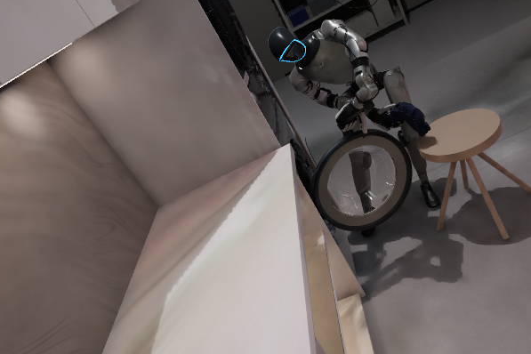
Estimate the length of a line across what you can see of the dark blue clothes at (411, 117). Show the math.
Actual size ≈ 17.7 cm
Edge pixels: (390, 108), (429, 125)
Size in the image = √((429 - 390)² + (125 - 108)²) = 43 px
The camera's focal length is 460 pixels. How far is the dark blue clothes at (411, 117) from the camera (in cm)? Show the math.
Depth = focal length × actual size / size in the image = 460 × 17.7 / 43 = 189.3 cm
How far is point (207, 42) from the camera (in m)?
1.547
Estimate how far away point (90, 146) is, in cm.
160.0
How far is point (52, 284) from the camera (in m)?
1.175
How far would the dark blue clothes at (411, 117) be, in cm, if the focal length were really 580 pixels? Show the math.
Depth = focal length × actual size / size in the image = 580 × 17.7 / 43 = 238.7 cm
